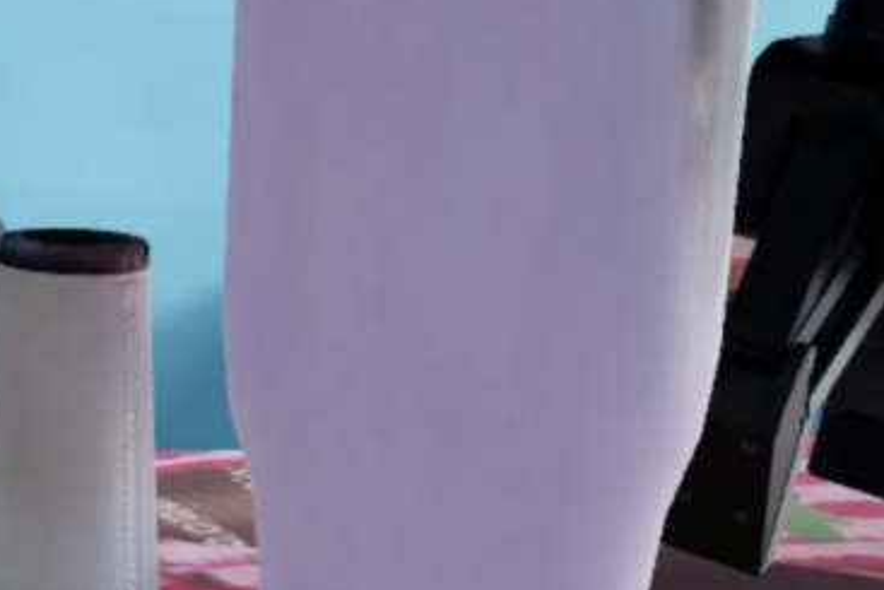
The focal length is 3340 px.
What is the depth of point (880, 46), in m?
0.765
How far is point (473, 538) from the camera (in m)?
0.564
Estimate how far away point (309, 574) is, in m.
0.581
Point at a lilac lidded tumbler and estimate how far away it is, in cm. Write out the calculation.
Location: (432, 446)
Endpoints: (243, 453), (683, 471)
Apparent span = √((683 − 243)² + (471 − 453)²) = 440 px
Real span ≈ 7.6 cm
Distance = focal length × real span ÷ apparent span = 3340 × 7.6 ÷ 440 = 57.7 cm
